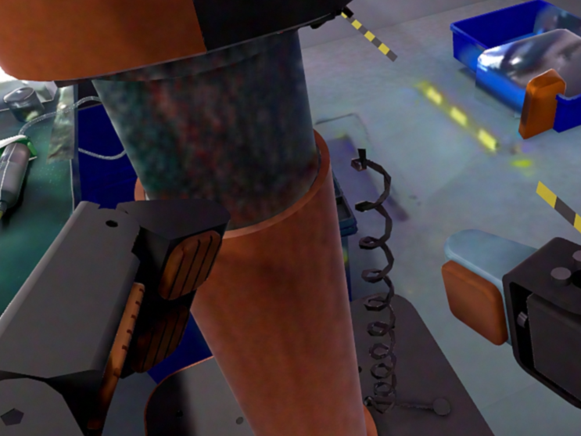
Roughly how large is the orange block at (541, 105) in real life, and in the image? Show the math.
Actual size ≈ 23.9 cm
Edges: (534, 136), (550, 68)
Size in pixels = √((550 - 534)² + (136 - 68)²) = 70 px
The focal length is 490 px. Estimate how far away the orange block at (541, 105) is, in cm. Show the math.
Depth = focal length × actual size / size in pixels = 490 × 23.9 / 70 = 167.3 cm
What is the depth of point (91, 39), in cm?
20.0
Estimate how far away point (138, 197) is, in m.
0.375
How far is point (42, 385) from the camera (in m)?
0.067
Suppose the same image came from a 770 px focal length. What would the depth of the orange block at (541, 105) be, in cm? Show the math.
Depth = focal length × actual size / size in pixels = 770 × 23.9 / 70 = 262.9 cm
